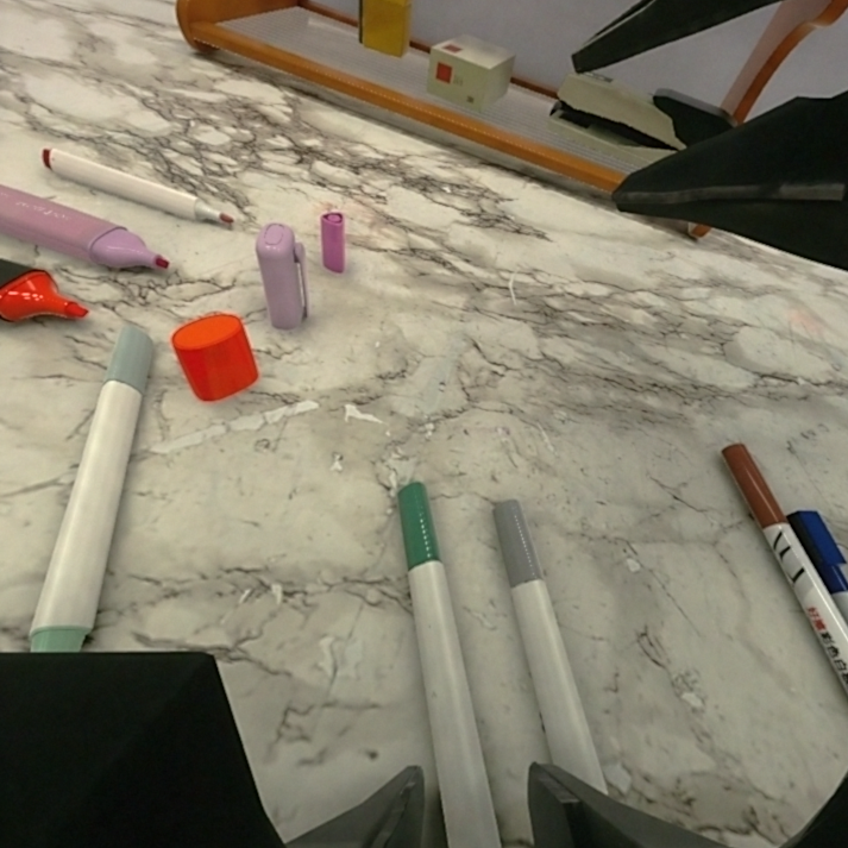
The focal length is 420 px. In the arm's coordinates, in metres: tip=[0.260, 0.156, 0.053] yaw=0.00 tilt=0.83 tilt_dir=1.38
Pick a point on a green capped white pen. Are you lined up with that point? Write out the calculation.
Green capped white pen: at (438, 670)
Going straight down, the gripper lands at: (465, 753)
Error right in the picture ≈ -0.007 m
Error up in the picture ≈ 0.019 m
Picture right, in the arm's axes = (cos(yaw), sin(yaw)) = (cos(0.00), sin(0.00)) = (1.000, 0.000)
Picture up, in the arm's axes = (-sin(yaw), cos(yaw)) = (0.000, 1.000)
Move = error right * picture right + error up * picture up = -0.007 * (1.000, 0.000) + 0.019 * (0.000, 1.000) = (-0.007, 0.019) m
Target = tip + move = (0.260, 0.156) + (-0.007, 0.019) = (0.253, 0.175) m
Distance to move = sqrt((-0.007)^2 + 0.019^2) = 0.02025 m
Lined up (within 0.02 m)? 0.02025 >= 0.02, so no
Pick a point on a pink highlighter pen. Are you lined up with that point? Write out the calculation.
Pink highlighter pen: at (55, 218)
Going straight down, the gripper lands at: (465, 753)
Error right in the picture ≈ -0.199 m
Error up in the picture ≈ 0.201 m
Picture right, in the arm's axes = (cos(yaw), sin(yaw)) = (cos(0.00), sin(0.00)) = (1.000, 0.000)
Picture up, in the arm's axes = (-sin(yaw), cos(yaw)) = (0.000, 1.000)
Move = error right * picture right + error up * picture up = -0.199 * (1.000, 0.000) + 0.201 * (0.000, 1.000) = (-0.199, 0.201) m
Target = tip + move = (0.260, 0.156) + (-0.199, 0.201) = (0.061, 0.357) m
Distance to move = sqrt((-0.199)^2 + 0.201^2) = 0.283 m
Lined up (within 0.02 m)? 0.283 >= 0.02, so no
